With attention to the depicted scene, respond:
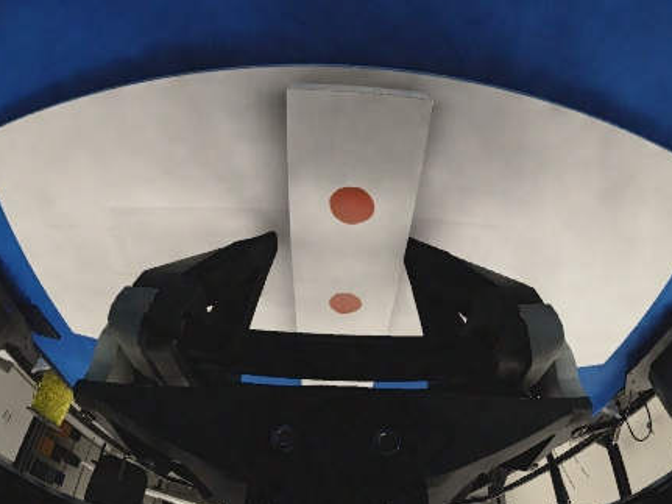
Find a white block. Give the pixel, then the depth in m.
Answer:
(350, 141), 0.119 m

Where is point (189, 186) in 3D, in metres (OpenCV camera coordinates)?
(-0.076, -0.034, 0.151)

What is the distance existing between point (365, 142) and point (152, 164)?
110mm

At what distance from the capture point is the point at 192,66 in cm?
12.9

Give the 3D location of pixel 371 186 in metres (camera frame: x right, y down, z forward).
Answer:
(0.015, -0.027, 0.130)

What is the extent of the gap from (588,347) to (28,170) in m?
0.474

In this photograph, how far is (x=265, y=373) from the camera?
0.280 feet

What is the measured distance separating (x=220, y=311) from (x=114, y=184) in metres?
0.104

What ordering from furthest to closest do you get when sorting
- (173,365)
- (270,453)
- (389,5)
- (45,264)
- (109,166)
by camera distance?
(45,264), (109,166), (389,5), (173,365), (270,453)

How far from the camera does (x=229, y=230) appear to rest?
0.167 meters

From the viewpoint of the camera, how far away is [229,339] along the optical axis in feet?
0.287

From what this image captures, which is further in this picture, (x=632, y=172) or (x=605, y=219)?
(x=605, y=219)

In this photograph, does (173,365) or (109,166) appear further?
(109,166)

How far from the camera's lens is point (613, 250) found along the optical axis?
0.516 ft

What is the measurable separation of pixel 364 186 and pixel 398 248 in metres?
0.036

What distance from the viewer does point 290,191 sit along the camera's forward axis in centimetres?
13.3

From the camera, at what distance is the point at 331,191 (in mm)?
132

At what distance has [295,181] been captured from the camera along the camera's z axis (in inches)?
5.14
